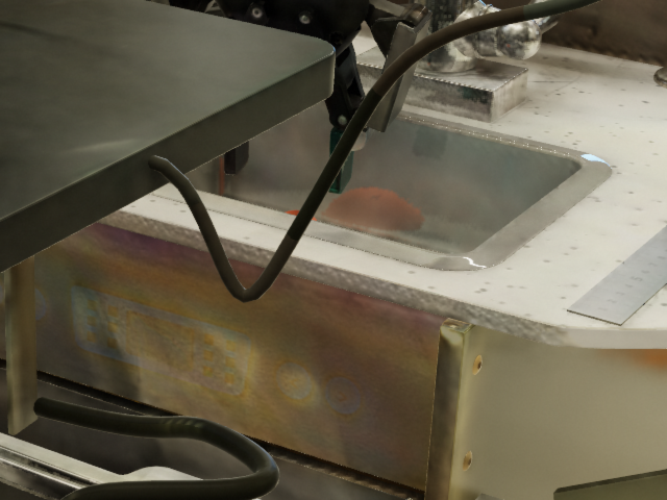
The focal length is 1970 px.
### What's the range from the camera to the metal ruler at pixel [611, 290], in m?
0.864 m.

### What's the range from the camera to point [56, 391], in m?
0.979 m.

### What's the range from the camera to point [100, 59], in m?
0.670 m.

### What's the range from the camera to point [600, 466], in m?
1.080 m.

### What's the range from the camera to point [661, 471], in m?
0.884 m.

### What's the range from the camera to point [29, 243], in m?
0.551 m.

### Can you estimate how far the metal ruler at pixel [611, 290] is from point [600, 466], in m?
0.239 m.

